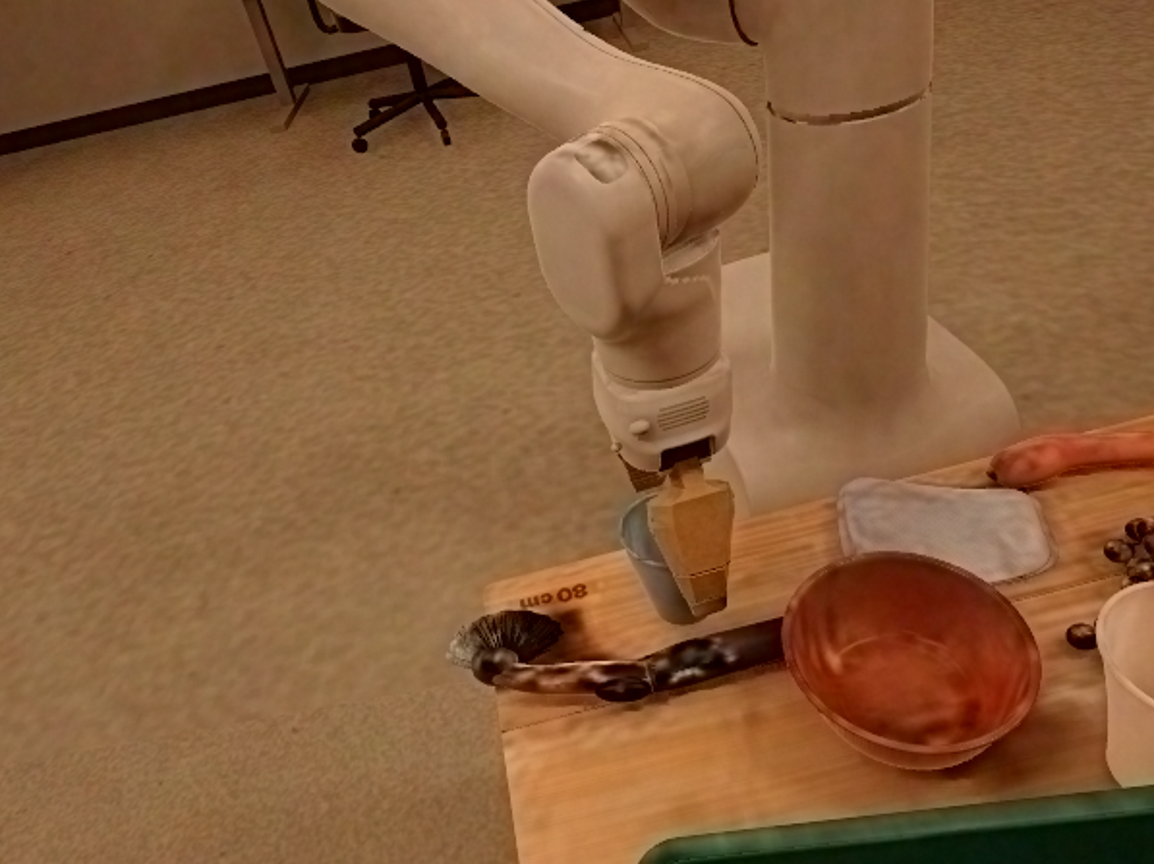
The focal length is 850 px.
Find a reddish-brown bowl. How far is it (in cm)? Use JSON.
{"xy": [940, 669], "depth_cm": 57.5}
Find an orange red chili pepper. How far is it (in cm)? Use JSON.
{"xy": [1139, 445], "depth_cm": 67.8}
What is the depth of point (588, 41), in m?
0.49
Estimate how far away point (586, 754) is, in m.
0.58
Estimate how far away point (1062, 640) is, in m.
0.58
